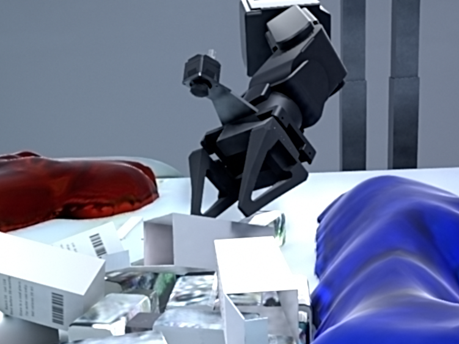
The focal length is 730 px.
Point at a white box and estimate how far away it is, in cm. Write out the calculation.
Position in the image: (0, 266)
Opposite edges: (6, 313), (26, 239)
Apparent size = sqrt((26 - 6)^2 + (313 - 239)^2) = 77 px
True size ≈ 6.1 cm
Depth = focal length * true size / apparent size = 730 * 6.1 / 77 = 57.8 cm
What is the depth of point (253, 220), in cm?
77.8
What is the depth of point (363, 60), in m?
1.341
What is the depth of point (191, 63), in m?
0.666
